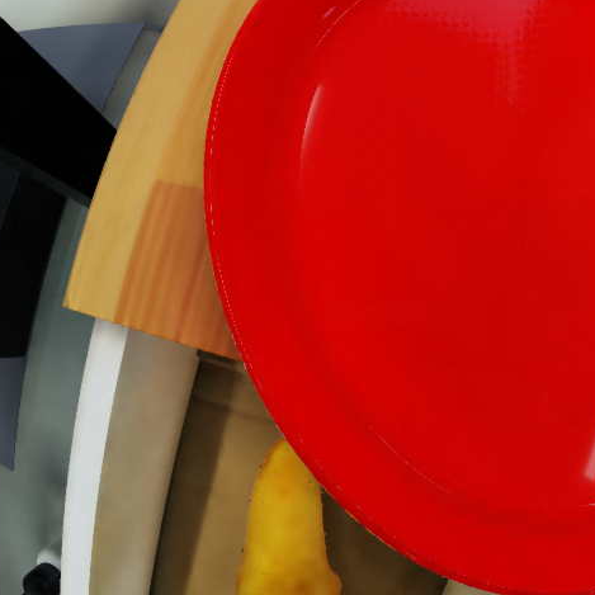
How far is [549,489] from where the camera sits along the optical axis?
0.259 feet

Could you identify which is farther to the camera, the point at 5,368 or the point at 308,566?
the point at 5,368

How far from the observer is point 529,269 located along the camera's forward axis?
0.270 ft

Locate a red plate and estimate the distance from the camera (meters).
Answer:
(503, 111), 0.086 meters

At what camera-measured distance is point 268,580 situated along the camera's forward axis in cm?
9.9

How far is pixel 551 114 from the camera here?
0.085 m

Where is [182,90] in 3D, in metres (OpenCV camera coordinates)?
(-0.029, -0.053, 0.097)

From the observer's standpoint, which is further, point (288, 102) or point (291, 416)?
point (288, 102)

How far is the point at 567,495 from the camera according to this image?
7.8cm

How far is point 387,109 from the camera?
89 millimetres

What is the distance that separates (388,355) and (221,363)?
0.105 m

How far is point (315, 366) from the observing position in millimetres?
83

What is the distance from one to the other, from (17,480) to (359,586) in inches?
31.50

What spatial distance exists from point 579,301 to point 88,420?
129mm

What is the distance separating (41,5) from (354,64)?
118.8 centimetres

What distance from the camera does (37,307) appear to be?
2.249 ft

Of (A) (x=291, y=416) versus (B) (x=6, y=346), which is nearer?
(A) (x=291, y=416)

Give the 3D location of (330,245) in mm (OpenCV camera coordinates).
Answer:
(7, -11, 87)
